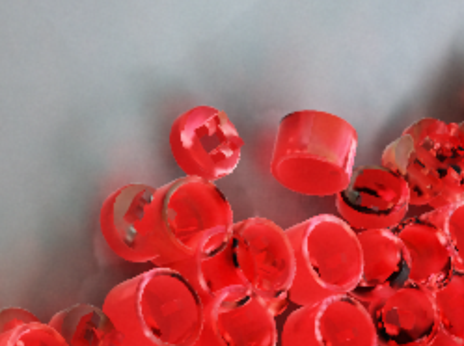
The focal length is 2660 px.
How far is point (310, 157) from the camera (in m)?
0.47
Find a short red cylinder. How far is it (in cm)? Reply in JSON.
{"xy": [200, 121], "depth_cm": 46.5}
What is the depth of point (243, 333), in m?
0.46
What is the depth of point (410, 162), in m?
0.50
